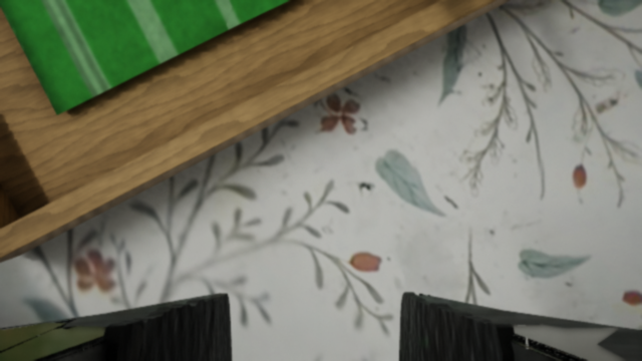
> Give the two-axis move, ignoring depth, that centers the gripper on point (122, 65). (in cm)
6.7 left; 1.8 up
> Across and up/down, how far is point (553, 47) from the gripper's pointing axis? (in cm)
8.7 right; 2.2 up
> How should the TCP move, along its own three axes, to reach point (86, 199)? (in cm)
7.1 left; 1.8 down; 12.2 forward
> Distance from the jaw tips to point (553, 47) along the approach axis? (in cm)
18.1
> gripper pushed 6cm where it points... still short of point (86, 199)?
Yes
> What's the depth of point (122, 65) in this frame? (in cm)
25.0
